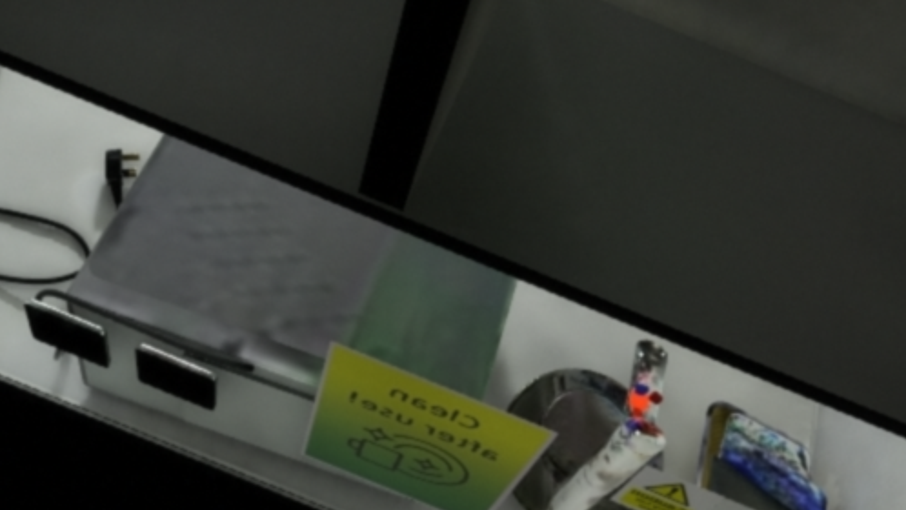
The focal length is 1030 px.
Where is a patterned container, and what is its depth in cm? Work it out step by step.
Pixel: (790, 448)
Opposite edges: (726, 420), (809, 465)
Span in the image = sqrt((809 - 726)^2 + (465 - 420)^2) = 94 px
True span: about 11.6 cm
Distance = focal length * true span / span in the image = 1030 * 11.6 / 94 = 127.1 cm
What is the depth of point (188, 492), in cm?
132.9
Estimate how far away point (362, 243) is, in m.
1.138
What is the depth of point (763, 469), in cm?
125.7
